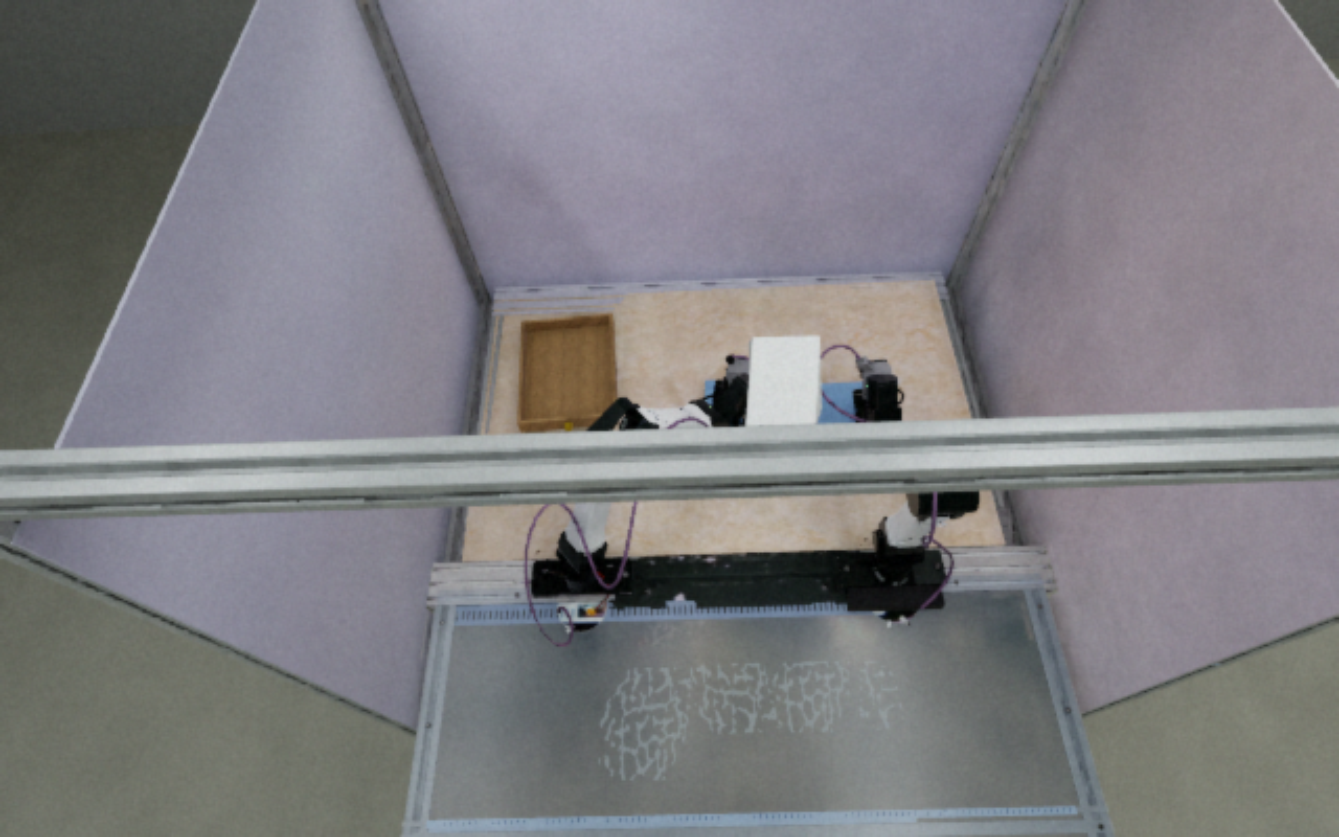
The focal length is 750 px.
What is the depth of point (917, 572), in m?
1.45
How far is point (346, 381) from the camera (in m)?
1.18
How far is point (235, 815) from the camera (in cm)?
201.7
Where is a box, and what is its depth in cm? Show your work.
Pixel: (572, 358)
Edges: (519, 375), (616, 370)
Span in the image = sqrt((616 - 519)**2 + (375 - 370)**2) = 97 px
Actual span ~ 23.3 cm
Depth = focal length * actual span / span in the image = 750 * 23.3 / 97 = 180.2 cm
